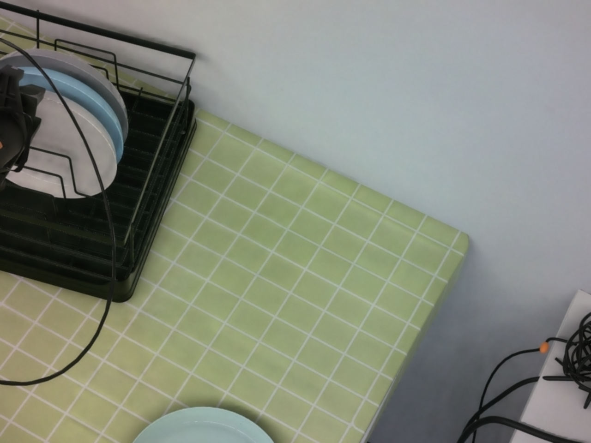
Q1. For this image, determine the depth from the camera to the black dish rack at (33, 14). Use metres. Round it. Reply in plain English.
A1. I'd estimate 1.7 metres.

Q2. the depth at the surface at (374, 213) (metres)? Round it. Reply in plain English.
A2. Somewhere near 1.7 metres.

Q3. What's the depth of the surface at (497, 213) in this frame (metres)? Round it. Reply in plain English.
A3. About 1.6 metres.

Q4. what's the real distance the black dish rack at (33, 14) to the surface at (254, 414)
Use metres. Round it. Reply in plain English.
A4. Looks like 0.6 metres.

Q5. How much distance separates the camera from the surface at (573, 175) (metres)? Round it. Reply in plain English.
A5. 1.5 metres from the camera.

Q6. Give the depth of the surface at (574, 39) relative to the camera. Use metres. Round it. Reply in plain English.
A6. I'd estimate 1.4 metres.

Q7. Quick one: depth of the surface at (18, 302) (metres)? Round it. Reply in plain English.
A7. The camera is 1.6 metres from the surface at (18, 302).

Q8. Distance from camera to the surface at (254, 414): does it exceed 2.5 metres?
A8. no

